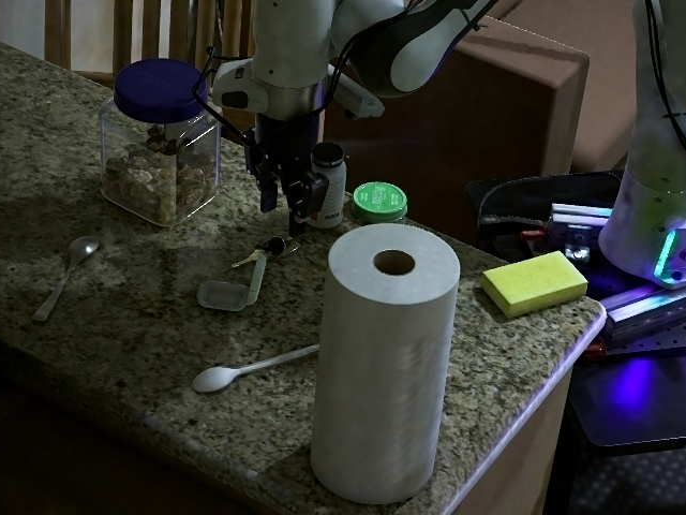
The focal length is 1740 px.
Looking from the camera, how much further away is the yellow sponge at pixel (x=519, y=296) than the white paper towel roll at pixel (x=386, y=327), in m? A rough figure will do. about 0.4 metres
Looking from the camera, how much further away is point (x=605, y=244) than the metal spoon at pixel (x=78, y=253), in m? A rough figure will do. about 0.3 metres
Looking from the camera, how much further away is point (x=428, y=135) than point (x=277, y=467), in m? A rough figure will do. about 1.4 metres
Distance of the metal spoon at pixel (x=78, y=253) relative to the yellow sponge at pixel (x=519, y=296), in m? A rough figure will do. about 0.5 metres
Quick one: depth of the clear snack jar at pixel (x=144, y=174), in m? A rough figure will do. about 2.2 metres
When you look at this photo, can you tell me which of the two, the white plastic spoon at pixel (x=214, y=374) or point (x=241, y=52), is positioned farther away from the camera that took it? point (x=241, y=52)
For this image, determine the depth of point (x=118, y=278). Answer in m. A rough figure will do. about 2.1 metres
